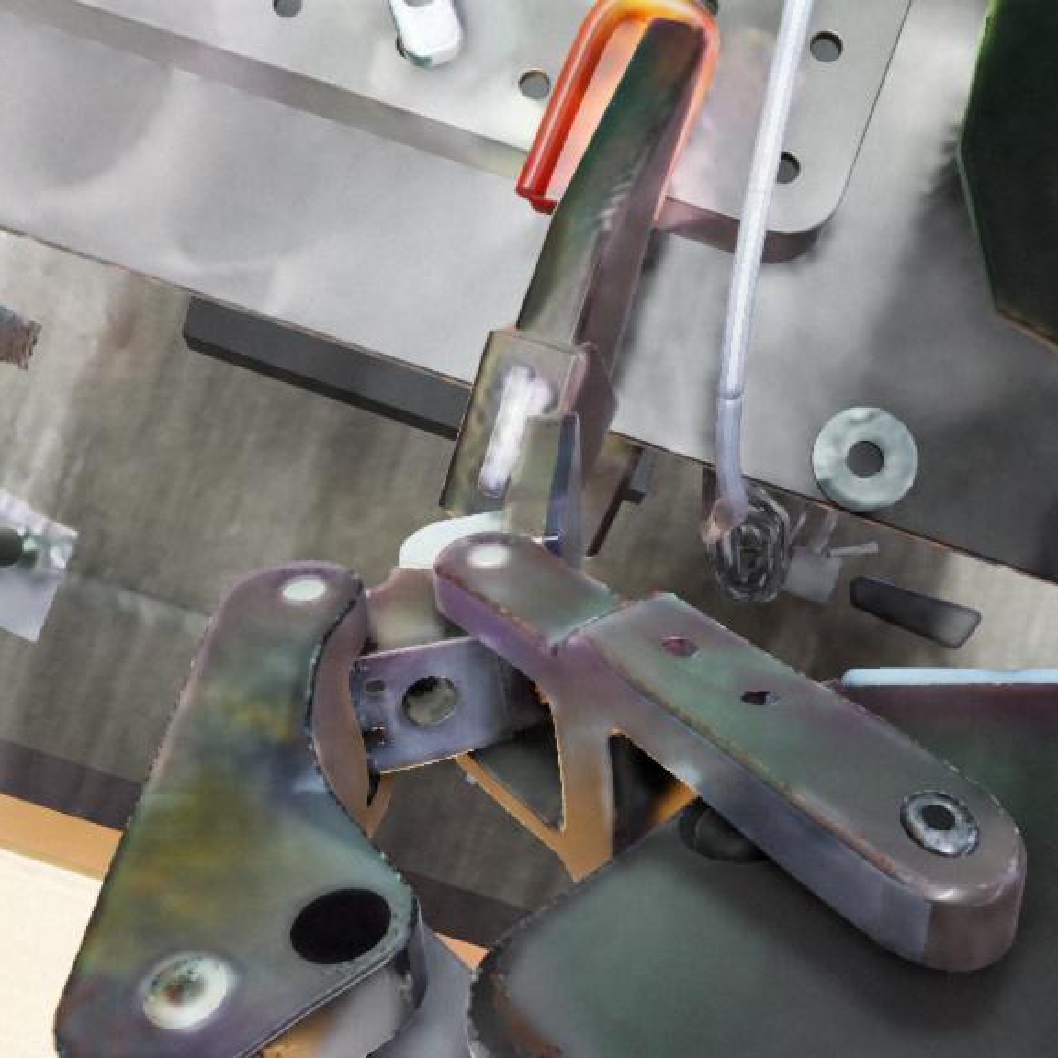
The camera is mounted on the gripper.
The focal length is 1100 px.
What is the depth value of the steel slide nut?
About 21.0 cm.

Estimate the steel washer's real width, not how big it looks in the image.
About 2.1 cm.

What depth does the camera see the steel washer at?
About 22.1 cm.

